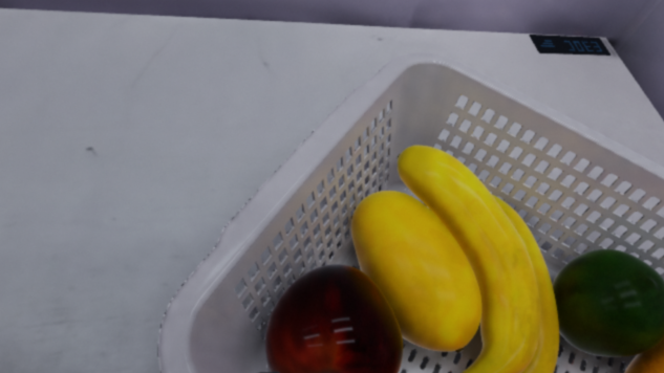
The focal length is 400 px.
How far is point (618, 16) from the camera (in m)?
0.548
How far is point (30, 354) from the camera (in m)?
0.244
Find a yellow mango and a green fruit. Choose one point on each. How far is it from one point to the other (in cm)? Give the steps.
Yellow mango: pixel (392, 220), depth ≈ 25.2 cm
Green fruit: pixel (626, 321), depth ≈ 25.2 cm
Difference in the image plane ≈ 15.9 cm
Depth difference = 25.2 - 25.2 = 0.0 cm
Straight-line distance = sqrt(difference in the image plane^2 + depth difference^2) = sqrt(15.9^2 + 0.0^2) = 15.9 cm
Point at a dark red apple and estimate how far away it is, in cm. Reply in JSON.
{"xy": [324, 323], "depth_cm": 19.8}
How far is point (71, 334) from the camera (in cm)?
25.3
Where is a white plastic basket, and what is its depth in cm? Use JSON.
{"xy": [205, 334], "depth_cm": 17.6}
